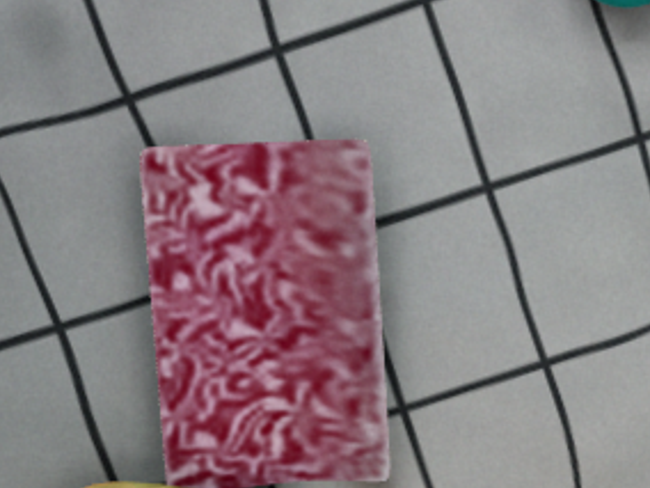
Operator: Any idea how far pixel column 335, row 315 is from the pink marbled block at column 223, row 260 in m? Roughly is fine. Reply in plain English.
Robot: Going straight from pixel column 335, row 315 to the pink marbled block at column 223, row 260 covers 0.03 m.
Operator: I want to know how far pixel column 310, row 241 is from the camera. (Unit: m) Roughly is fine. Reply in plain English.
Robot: The camera is separated from pixel column 310, row 241 by 0.24 m.
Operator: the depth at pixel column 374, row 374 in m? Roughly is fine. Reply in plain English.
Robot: The z-distance from the camera to pixel column 374, row 374 is 0.24 m.
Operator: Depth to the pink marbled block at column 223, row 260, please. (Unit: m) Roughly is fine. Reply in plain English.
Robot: Seen from the camera, the pink marbled block at column 223, row 260 lies at a depth of 0.24 m.
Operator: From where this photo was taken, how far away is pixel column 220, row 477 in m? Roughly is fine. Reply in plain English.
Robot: By my estimate, pixel column 220, row 477 is 0.24 m from the camera.
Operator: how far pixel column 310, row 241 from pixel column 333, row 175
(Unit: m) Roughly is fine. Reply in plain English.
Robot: Measured point to point, pixel column 310, row 241 and pixel column 333, row 175 are 0.02 m apart.
